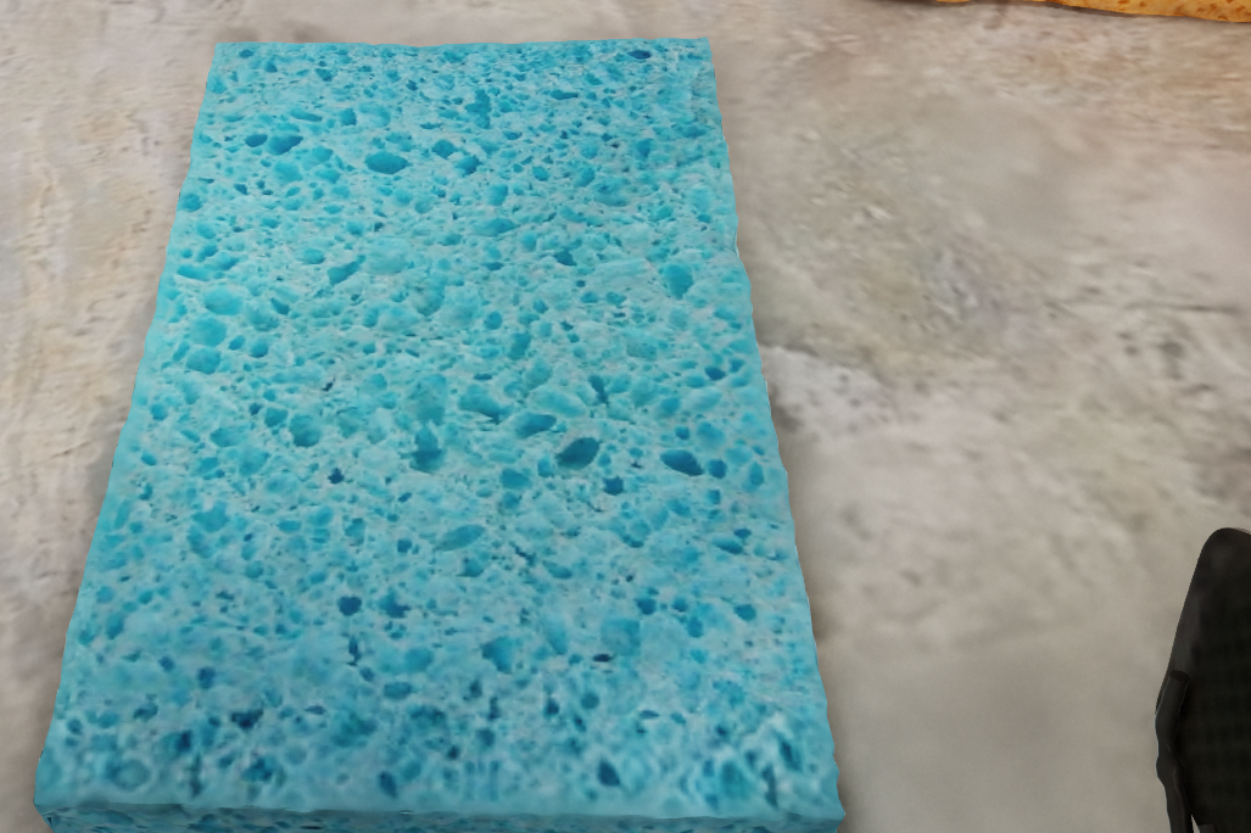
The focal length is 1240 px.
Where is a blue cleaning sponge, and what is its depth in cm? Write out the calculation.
Location: (316, 607)
Edge pixels: (112, 463), (782, 463)
Size in pixels = 782 − 112 = 670 px
Real size ≈ 7.5 cm
Depth = focal length × real size ÷ size in pixels = 1240 × 7.5 ÷ 670 = 13.9 cm
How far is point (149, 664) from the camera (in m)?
0.124
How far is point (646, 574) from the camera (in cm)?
12.9
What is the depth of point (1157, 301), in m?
0.173
